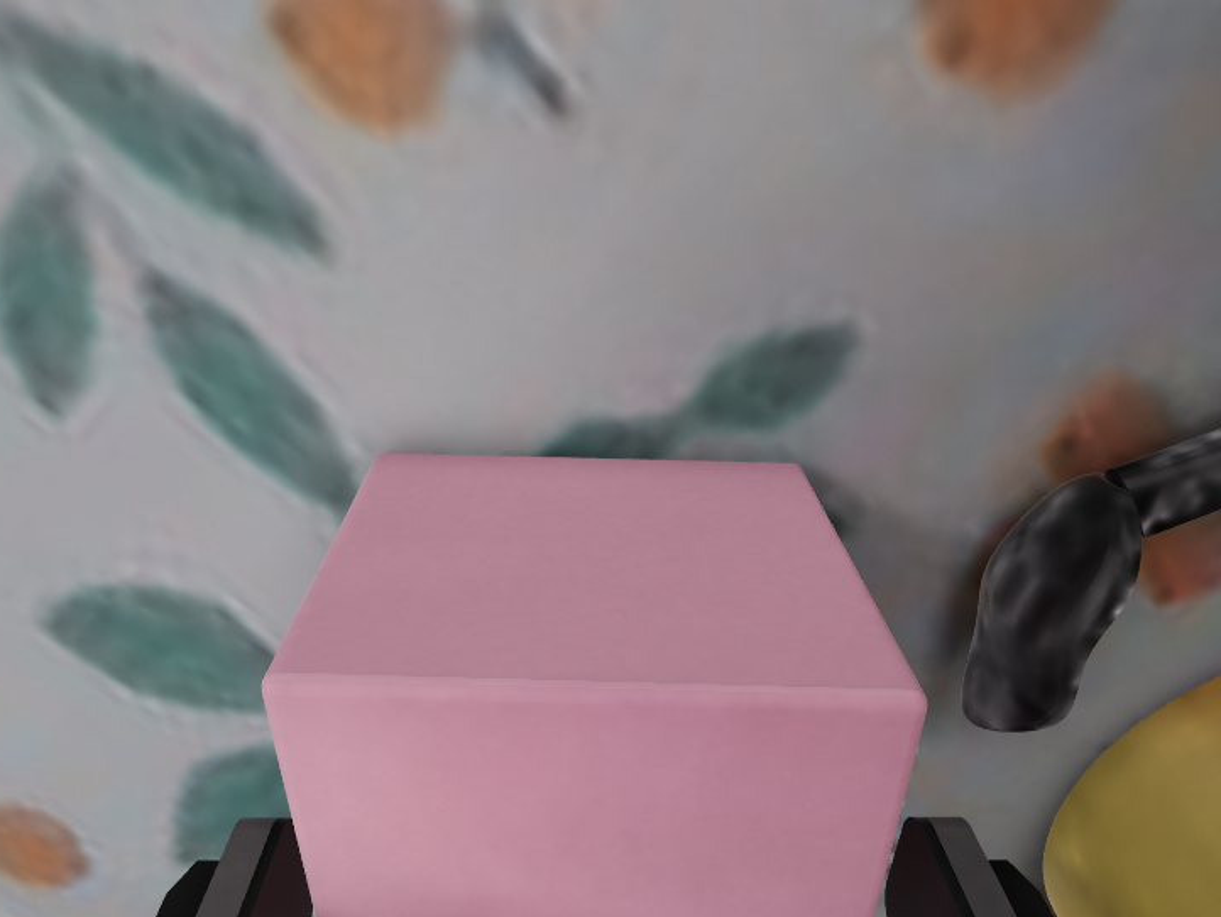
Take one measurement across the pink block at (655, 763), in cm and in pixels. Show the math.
True size ≈ 6.9 cm
Edges: (277, 755), (911, 770)
Size in pixels = sqrt((911 - 277)^2 + (770 - 755)^2) = 634 px
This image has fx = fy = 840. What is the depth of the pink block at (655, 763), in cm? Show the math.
Distance from the camera = focal length * true size / size in pixels = 840 * 6.9 / 634 = 9.1 cm
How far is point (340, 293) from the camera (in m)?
0.125
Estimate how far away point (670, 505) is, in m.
0.122
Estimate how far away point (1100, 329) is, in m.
0.127
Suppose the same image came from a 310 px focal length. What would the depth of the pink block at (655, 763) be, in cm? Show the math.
Distance from the camera = focal length * true size / size in pixels = 310 * 6.9 / 634 = 3.4 cm
